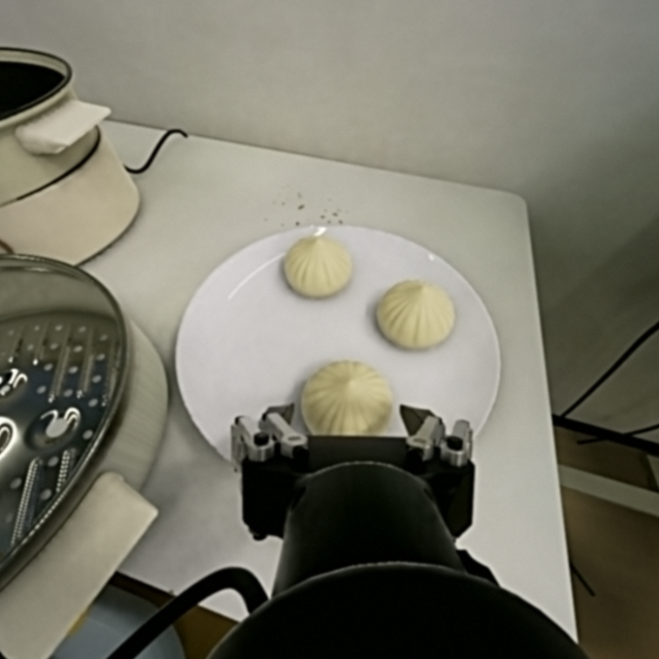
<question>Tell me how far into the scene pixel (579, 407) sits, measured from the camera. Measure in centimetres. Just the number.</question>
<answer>87.4</answer>
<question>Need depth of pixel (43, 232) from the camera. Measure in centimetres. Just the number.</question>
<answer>32.6</answer>
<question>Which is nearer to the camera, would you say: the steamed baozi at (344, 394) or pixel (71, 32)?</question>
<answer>steamed baozi at (344, 394)</answer>
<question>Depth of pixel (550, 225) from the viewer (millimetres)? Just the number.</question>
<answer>500</answer>
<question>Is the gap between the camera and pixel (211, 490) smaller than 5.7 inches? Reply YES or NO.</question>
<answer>NO</answer>
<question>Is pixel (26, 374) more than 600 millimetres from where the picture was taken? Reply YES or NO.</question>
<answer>NO</answer>
